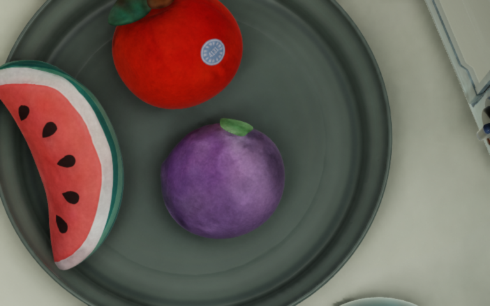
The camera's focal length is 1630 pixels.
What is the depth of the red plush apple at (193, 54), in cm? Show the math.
Actual size ~ 8.0 cm
Opposite edges: (112, 54), (242, 54)
Apparent size = 242 - 112 = 130 px
Distance = focal length * actual size / apparent size = 1630 * 8.0 / 130 = 100.3 cm
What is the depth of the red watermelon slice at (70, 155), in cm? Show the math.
Actual size ~ 12.0 cm
Opposite edges: (39, 60), (100, 244)
Apparent size = sqrt((100 - 39)**2 + (244 - 60)**2) = 194 px
Distance = focal length * actual size / apparent size = 1630 * 12.0 / 194 = 100.8 cm
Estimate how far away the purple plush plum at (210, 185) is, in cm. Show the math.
Actual size ~ 7.8 cm
Opposite edges: (165, 204), (281, 156)
Apparent size = sqrt((281 - 165)**2 + (204 - 156)**2) = 126 px
Distance = focal length * actual size / apparent size = 1630 * 7.8 / 126 = 100.9 cm
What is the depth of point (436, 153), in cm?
105.9
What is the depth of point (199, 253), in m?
1.036
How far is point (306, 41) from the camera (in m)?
1.062
